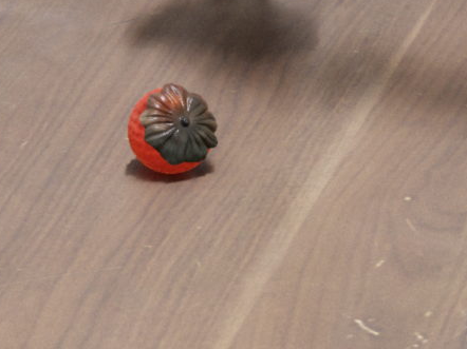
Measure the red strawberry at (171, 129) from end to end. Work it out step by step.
Real size ≈ 4.4 cm
Edge pixels: (135, 154), (208, 105)
Apparent size = √((208 - 135)² + (154 - 105)²) = 88 px
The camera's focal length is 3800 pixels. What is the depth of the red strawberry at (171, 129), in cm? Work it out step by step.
Depth = focal length · real size / apparent size = 3800 · 4.4 / 88 = 190.0 cm
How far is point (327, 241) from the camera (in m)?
1.796
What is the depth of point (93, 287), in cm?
175.1
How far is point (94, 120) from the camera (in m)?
1.995
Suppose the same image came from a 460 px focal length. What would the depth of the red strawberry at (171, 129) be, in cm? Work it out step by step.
Depth = focal length · real size / apparent size = 460 · 4.4 / 88 = 23.0 cm
